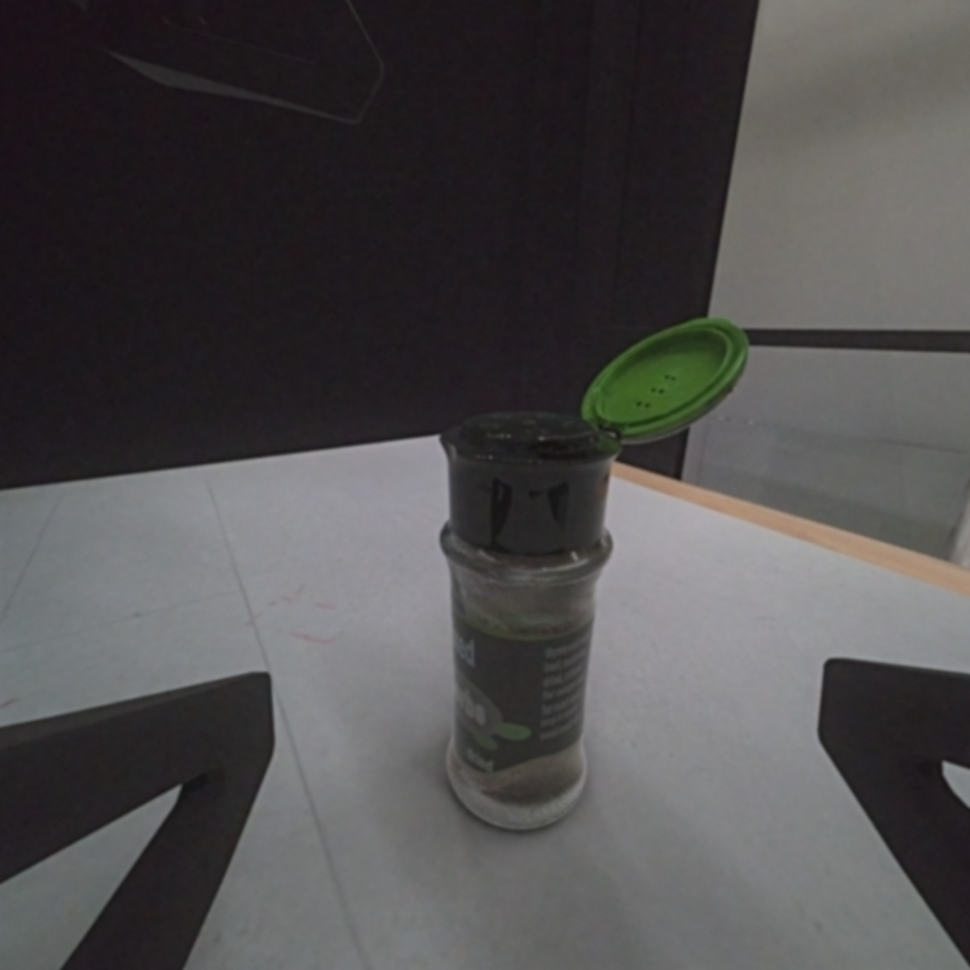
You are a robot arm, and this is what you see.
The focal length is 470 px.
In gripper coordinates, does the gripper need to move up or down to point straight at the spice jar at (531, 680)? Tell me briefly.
Move down.
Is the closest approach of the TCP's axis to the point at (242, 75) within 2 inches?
nope
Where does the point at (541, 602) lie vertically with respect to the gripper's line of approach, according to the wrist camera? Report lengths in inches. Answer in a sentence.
In gripper coordinates, the vertical delta from the gripper's pointing axis to the point at (541, 602) is 0.3 inches up.
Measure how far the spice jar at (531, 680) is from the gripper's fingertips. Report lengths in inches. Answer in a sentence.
Measured at the fingertips, my distance to the spice jar is 1.3 inches.
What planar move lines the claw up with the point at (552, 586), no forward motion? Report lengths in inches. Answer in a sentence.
Pointing the fingers straight at the point at (552, 586) calls for a shift of 0.2 inches right and 0.5 inches up.
